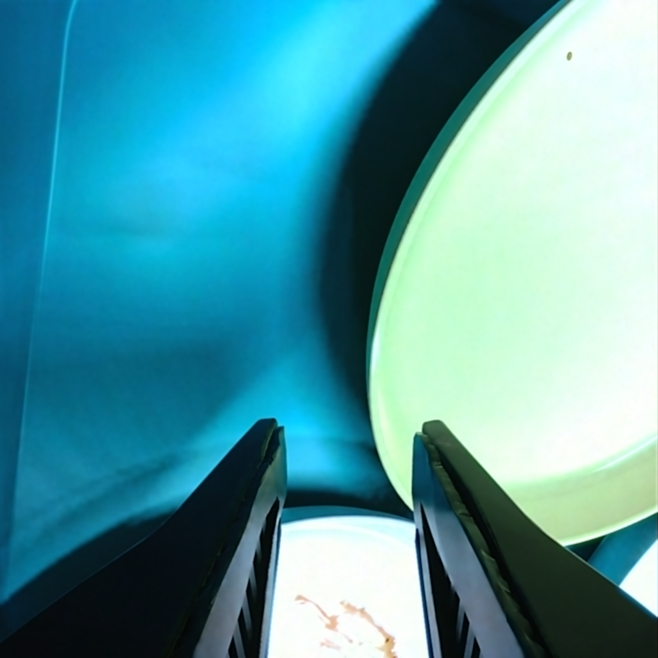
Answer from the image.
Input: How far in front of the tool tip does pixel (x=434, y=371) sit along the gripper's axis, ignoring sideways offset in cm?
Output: 5.7 cm
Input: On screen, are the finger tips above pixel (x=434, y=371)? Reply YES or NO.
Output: NO
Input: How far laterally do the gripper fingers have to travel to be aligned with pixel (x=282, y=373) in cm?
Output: left 1.7 cm
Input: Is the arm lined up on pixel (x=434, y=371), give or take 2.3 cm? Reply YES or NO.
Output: NO
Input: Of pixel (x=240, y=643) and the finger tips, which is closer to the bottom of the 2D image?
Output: pixel (x=240, y=643)
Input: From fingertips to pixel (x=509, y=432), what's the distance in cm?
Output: 10.3 cm
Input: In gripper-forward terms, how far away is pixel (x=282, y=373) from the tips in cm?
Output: 4.8 cm
